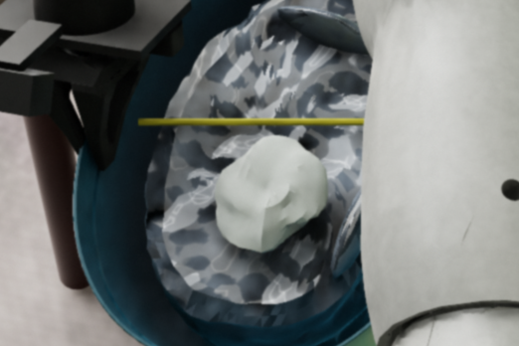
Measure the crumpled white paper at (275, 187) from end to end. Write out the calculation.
Actual size ≈ 6.9 cm
Endpoints: (219, 230), (316, 157)
Apparent size = √((316 - 219)² + (230 - 157)²) = 121 px
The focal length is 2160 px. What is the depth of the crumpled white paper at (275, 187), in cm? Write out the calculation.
Distance from the camera = focal length · actual size / apparent size = 2160 · 6.9 / 121 = 123.2 cm
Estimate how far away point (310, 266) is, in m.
1.241
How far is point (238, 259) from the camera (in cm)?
124.9
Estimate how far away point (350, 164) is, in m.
1.257
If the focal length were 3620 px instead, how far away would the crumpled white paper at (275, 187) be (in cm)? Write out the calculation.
Distance from the camera = focal length · actual size / apparent size = 3620 · 6.9 / 121 = 206.4 cm
